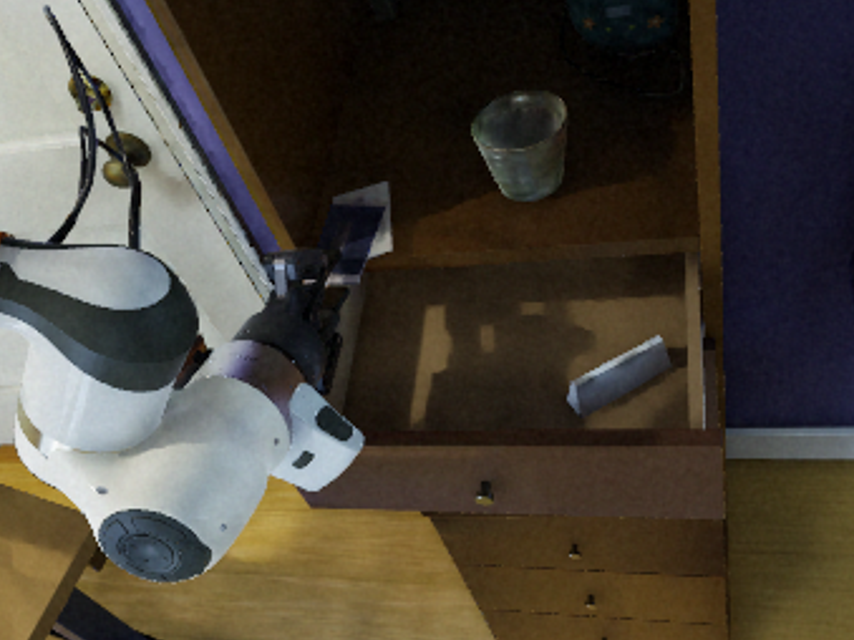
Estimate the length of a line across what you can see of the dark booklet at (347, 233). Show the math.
Real size ~ 6.6 cm
Endpoints: (320, 235), (390, 231)
Size in pixels = sqrt((390 - 320)**2 + (235 - 231)**2) = 70 px
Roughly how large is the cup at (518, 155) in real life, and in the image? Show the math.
Real size ~ 9.3 cm
Endpoints: (518, 90), (518, 200)
Size in pixels = 200 - 90 = 110 px
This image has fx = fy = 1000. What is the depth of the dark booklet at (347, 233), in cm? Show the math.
Distance from the camera = focal length * real size / size in pixels = 1000 * 6.6 / 70 = 94.3 cm
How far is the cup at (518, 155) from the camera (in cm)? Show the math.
Distance from the camera = focal length * real size / size in pixels = 1000 * 9.3 / 110 = 84.5 cm
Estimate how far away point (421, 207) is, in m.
0.92
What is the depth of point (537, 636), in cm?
160.3
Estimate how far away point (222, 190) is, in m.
1.48
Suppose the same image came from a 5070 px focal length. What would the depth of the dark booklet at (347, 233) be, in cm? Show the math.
Distance from the camera = focal length * real size / size in pixels = 5070 * 6.6 / 70 = 478.0 cm
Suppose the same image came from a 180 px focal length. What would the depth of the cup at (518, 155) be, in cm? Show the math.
Distance from the camera = focal length * real size / size in pixels = 180 * 9.3 / 110 = 15.2 cm
